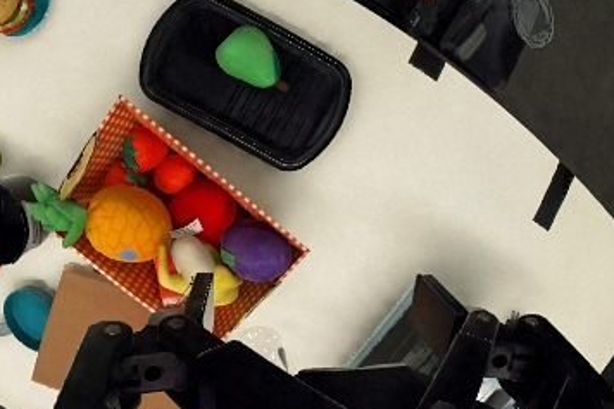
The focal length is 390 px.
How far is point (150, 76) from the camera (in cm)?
44.1
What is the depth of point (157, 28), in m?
0.42
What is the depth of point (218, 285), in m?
0.43
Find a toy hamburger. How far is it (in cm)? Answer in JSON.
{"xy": [9, 11], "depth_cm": 38.0}
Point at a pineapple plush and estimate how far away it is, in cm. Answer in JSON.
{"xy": [126, 221], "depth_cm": 39.1}
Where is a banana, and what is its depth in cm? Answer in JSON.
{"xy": [202, 259], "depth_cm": 42.0}
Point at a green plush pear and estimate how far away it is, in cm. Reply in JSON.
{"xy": [254, 68], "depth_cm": 41.4}
